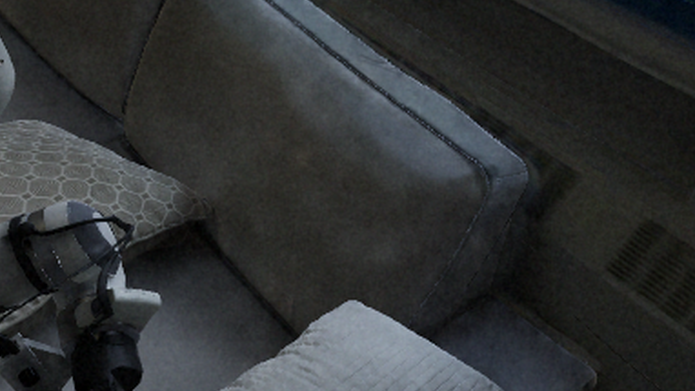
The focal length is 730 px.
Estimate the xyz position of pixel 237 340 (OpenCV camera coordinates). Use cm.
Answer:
(-18.4, 24.5, 126.6)

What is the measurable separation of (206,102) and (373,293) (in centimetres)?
53.2

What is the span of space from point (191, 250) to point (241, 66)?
366 mm

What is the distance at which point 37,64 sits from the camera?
191.9 centimetres

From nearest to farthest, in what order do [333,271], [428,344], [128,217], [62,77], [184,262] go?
[428,344] < [333,271] < [128,217] < [184,262] < [62,77]

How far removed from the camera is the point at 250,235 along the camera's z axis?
135.9cm

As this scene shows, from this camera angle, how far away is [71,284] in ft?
2.98

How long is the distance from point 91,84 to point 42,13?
25.2 centimetres

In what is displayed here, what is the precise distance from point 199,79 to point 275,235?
0.37 metres

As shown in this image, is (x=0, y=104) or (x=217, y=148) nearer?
(x=0, y=104)

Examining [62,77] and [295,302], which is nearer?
[295,302]

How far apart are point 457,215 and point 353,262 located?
0.634 ft

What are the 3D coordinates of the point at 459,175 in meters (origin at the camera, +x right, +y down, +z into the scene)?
(0.171, -0.031, 1.103)

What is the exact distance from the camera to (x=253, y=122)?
1346mm

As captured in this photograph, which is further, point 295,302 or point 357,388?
point 295,302

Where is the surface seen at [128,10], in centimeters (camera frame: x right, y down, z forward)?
(-48.4, -41.3, 165.4)

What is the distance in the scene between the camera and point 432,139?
114.6 cm

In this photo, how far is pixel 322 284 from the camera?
1225 mm

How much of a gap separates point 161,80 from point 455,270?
0.78m

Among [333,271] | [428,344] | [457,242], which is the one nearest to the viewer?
[428,344]

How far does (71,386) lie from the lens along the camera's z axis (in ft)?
3.74

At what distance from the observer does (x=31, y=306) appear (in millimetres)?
1138

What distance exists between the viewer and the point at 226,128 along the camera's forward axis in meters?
1.39
